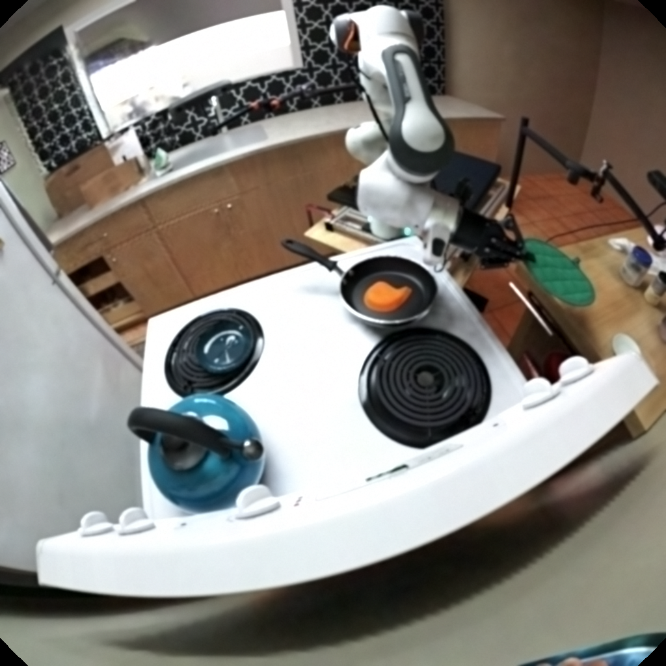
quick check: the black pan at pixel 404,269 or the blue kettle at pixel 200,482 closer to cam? That would be the blue kettle.
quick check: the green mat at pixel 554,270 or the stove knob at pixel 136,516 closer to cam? That would be the stove knob.
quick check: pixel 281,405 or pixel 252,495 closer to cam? That would be pixel 252,495.
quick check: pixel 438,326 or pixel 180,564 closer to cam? That would be pixel 180,564.
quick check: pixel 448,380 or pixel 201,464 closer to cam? That would be pixel 201,464.
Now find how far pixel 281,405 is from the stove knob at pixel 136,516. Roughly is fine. That's roughly 0.32m.
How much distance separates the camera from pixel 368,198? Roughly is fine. Maybe 0.48m.
